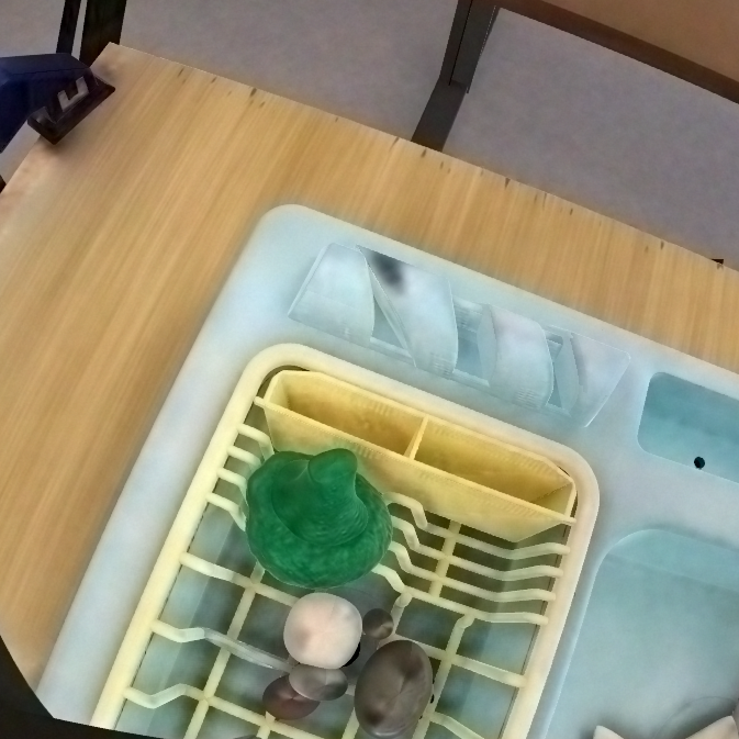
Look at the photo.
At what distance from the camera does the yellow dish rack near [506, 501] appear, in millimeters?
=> 234 millimeters.
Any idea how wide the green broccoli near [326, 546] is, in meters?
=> 0.048 meters.
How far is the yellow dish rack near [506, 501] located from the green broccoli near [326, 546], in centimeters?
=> 6.3 centimeters.
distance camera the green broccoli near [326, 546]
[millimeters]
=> 211 millimeters.
